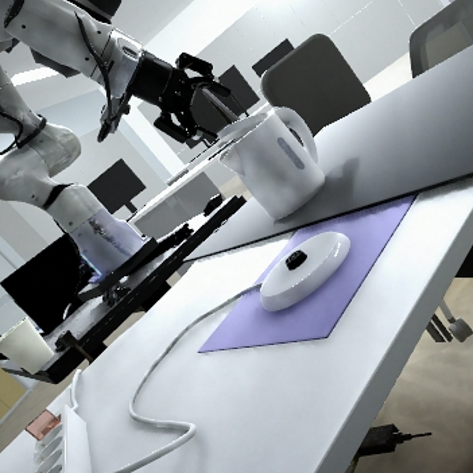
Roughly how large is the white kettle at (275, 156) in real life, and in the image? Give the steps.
True size ≈ 18.1 cm
Edges: (242, 120), (312, 197)
Size in the image = √((312 − 242)² + (197 − 120)²) = 104 px
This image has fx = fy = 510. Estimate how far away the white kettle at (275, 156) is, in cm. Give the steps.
Depth = focal length × true size / size in the image = 510 × 18.1 / 104 = 88.8 cm
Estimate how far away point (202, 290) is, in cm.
91.1
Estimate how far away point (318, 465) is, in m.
0.339
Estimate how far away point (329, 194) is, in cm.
84.2
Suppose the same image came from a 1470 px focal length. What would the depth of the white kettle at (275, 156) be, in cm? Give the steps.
Depth = focal length × true size / size in the image = 1470 × 18.1 / 104 = 255.8 cm
